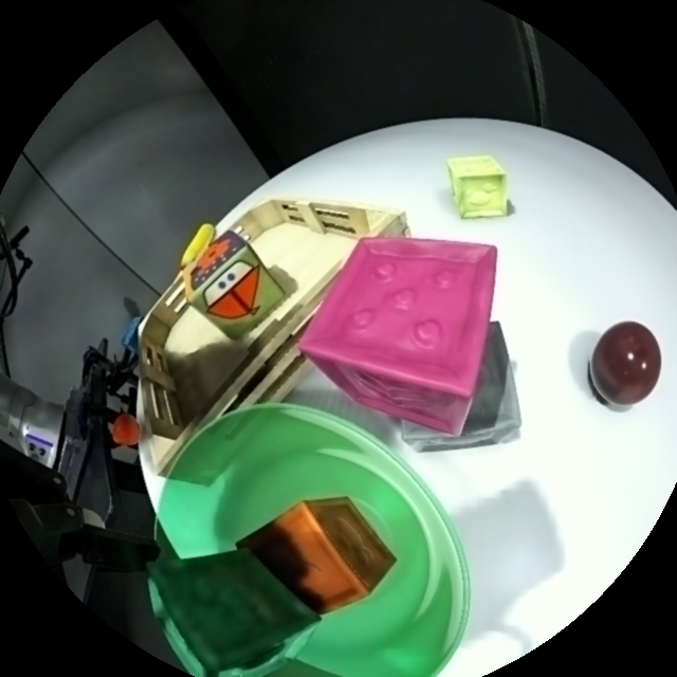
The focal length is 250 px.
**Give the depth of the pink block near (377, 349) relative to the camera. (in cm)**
7.0

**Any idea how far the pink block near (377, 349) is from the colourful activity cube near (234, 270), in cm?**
19.0

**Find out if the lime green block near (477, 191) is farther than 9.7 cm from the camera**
yep

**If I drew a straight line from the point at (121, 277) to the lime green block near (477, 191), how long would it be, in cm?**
152.5

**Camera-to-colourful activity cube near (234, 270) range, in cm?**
21.3

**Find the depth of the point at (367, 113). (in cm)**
72.9

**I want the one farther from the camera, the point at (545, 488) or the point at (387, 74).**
point at (387, 74)

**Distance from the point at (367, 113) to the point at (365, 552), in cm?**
119.6

